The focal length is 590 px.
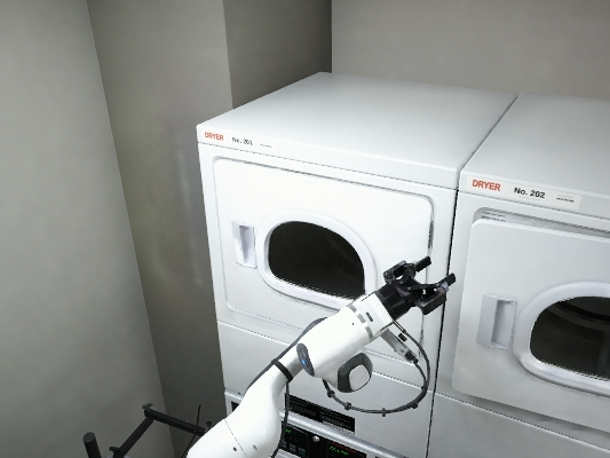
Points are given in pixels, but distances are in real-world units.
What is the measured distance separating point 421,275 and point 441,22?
988mm

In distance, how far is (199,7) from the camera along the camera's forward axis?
1596 mm

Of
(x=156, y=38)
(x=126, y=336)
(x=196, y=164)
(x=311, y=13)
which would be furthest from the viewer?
(x=126, y=336)

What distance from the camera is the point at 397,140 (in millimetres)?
1394

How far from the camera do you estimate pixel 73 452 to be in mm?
2126

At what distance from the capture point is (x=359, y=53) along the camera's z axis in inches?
83.69

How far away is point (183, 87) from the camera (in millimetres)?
1744

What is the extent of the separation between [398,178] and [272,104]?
0.540 m

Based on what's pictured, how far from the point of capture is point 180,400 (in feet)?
8.158

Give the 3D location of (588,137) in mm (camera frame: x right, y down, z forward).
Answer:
(675, -216, 1392)

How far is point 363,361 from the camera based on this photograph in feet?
3.791

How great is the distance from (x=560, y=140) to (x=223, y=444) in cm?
100.9

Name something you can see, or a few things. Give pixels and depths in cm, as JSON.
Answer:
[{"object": "dryer door", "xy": [602, 357], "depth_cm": 122.1}]

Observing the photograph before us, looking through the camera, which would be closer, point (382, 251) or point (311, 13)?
point (382, 251)

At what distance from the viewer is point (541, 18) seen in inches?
70.70

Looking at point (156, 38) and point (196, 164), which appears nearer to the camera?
point (156, 38)

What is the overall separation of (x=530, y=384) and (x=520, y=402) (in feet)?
0.206

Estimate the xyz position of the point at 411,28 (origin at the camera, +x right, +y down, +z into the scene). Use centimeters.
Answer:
(36.2, -68.2, 199.8)
